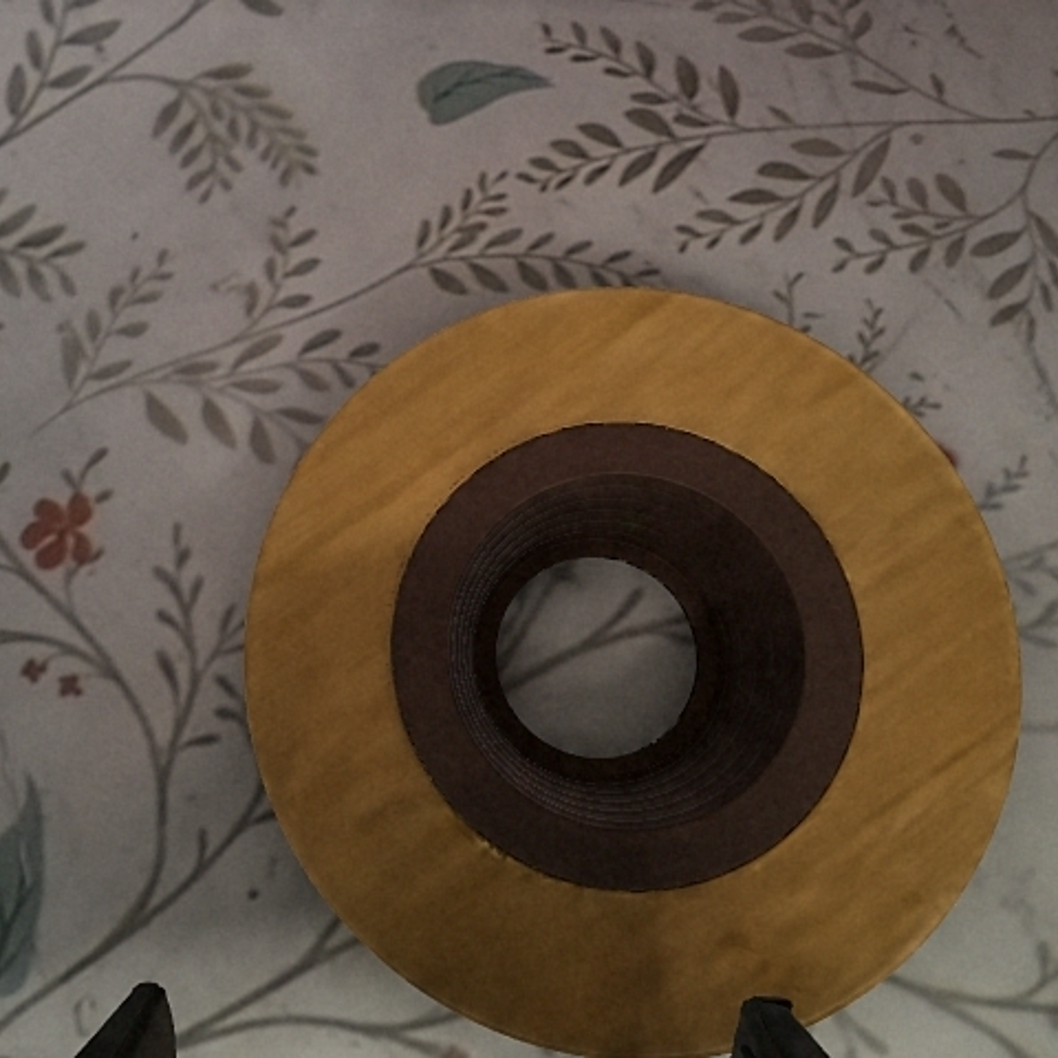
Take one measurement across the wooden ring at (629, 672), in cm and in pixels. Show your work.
Actual span ≈ 9.9 cm
Endpoints: (244, 672), (1022, 672)
Span in pixels = 1022 - 244 = 778 px
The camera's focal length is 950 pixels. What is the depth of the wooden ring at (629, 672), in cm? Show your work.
Distance = focal length * actual span / span in pixels = 950 * 9.9 / 778 = 12.1 cm
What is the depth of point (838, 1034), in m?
0.139
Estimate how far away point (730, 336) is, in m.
0.130
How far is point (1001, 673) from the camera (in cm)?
12.0
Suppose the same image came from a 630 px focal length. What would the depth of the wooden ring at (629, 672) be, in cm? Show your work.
Distance = focal length * actual span / span in pixels = 630 * 9.9 / 778 = 8.0 cm
